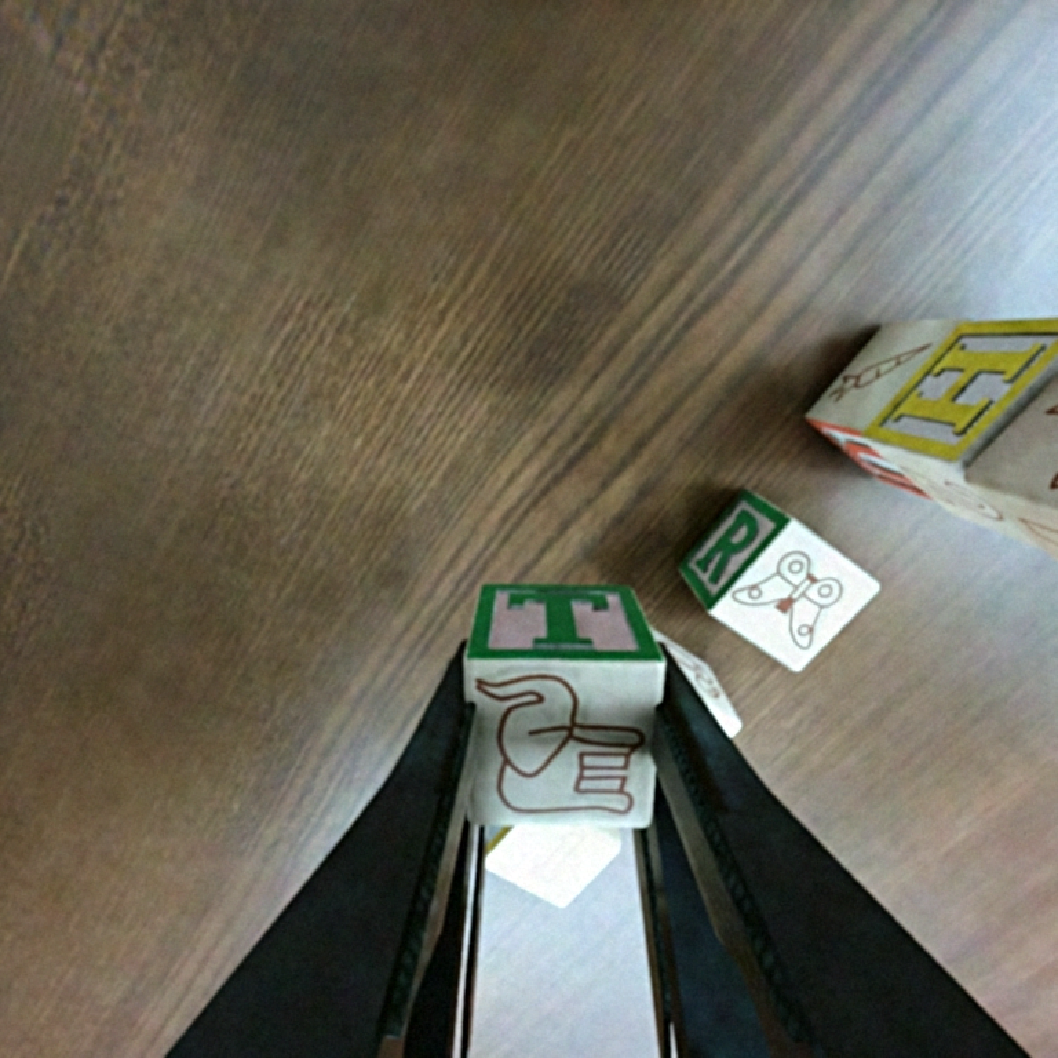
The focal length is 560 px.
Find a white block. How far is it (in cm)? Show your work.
Pixel: (576, 752)
Edge pixels: (562, 826), (565, 584)
Span in the image = √((565 - 562)² + (826 - 584)²) = 242 px
Real span ≈ 4.0 cm
Depth = focal length · real span / span in the image = 560 · 4.0 / 242 = 9.3 cm
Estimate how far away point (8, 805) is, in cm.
19.0
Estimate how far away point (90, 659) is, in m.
0.173
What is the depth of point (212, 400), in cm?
14.9
